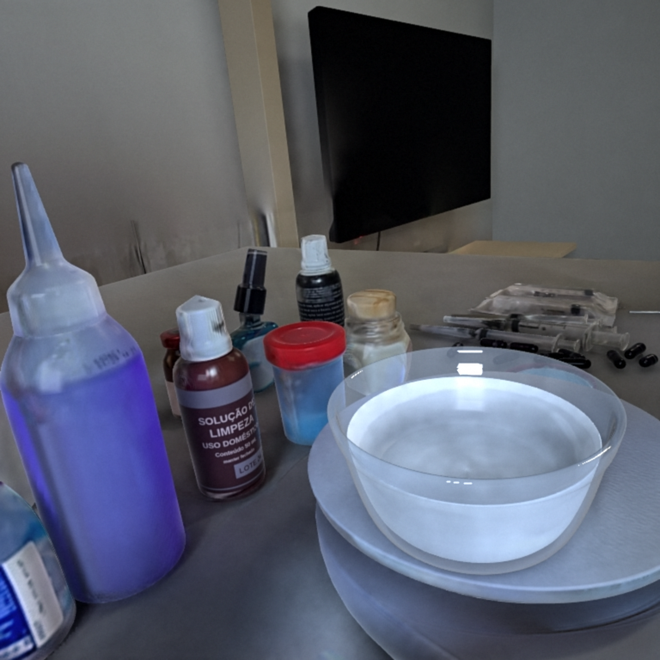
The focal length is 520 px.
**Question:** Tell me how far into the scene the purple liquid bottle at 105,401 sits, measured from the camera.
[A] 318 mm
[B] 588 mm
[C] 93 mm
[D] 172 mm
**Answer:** [D]

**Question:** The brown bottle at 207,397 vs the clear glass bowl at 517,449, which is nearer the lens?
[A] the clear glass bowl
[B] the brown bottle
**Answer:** [A]

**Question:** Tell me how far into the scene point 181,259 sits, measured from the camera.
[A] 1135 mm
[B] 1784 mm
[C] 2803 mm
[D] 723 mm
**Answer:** [A]

